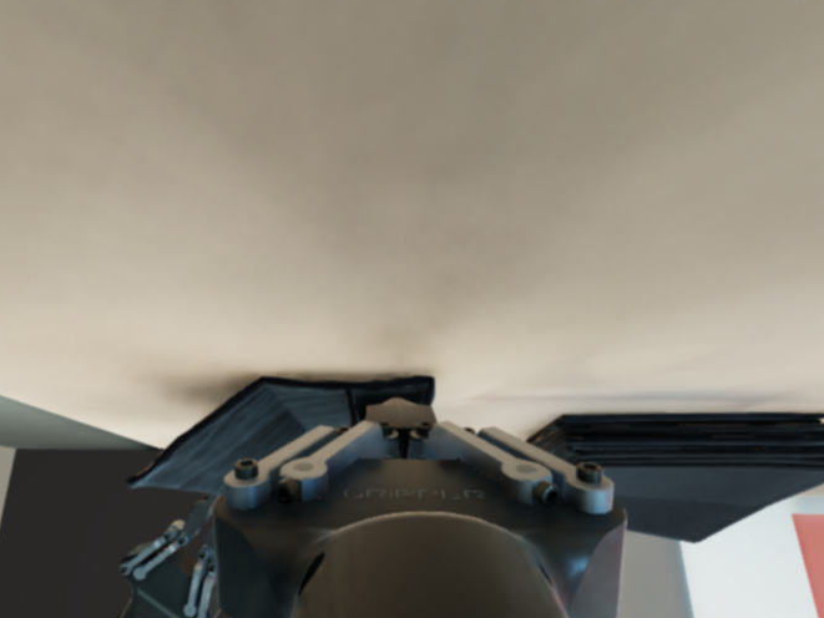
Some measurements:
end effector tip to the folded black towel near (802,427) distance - 28.7 centimetres.
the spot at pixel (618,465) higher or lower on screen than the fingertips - Lower.
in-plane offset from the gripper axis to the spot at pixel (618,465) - 15.4 centimetres to the right, then 7.7 centimetres down.
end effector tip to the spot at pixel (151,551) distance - 30.9 centimetres.
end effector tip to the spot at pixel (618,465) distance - 20.1 centimetres.
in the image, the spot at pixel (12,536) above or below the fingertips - Below.
